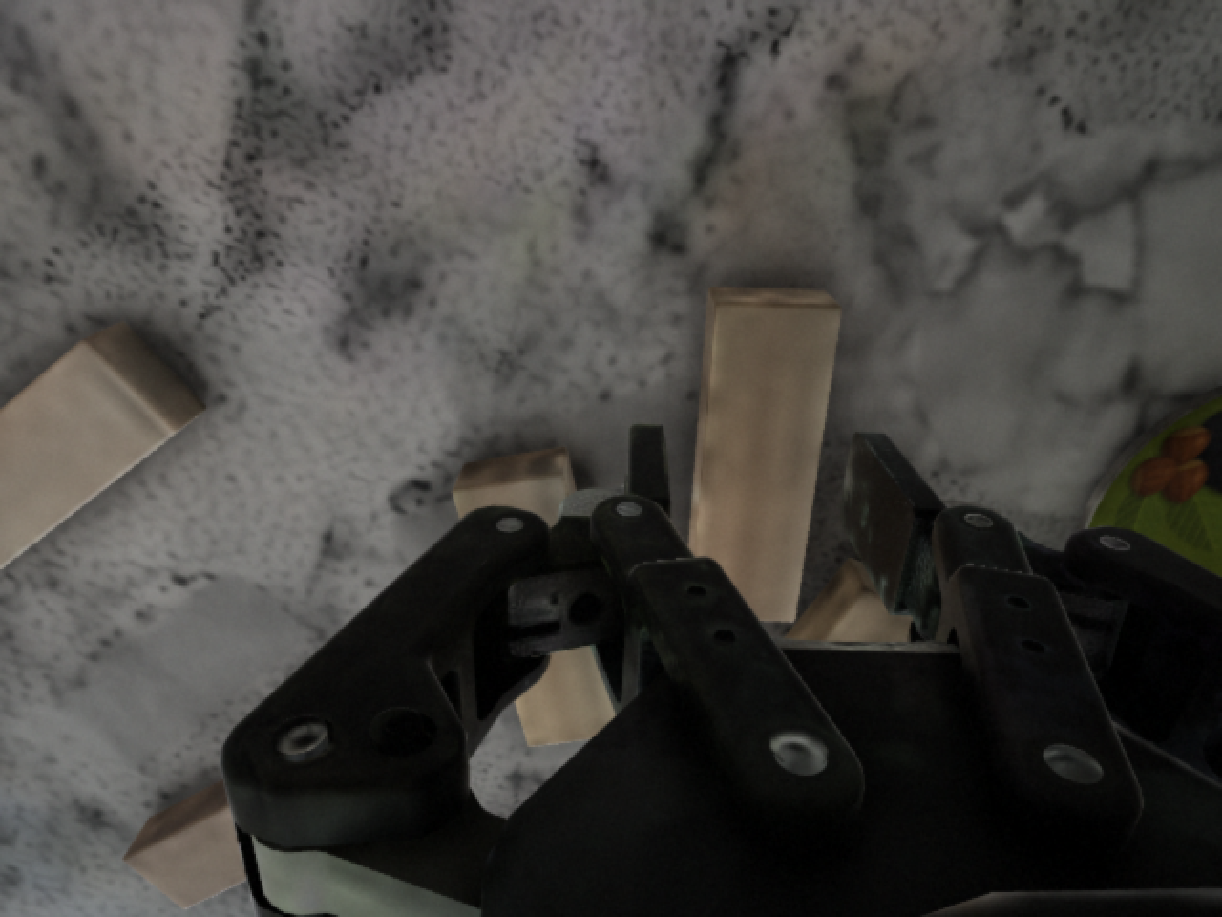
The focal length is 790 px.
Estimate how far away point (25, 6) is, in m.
0.15
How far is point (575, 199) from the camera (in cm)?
16.2
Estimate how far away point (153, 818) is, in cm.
23.2
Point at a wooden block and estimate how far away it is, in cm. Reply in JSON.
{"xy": [737, 447], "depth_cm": 16.7}
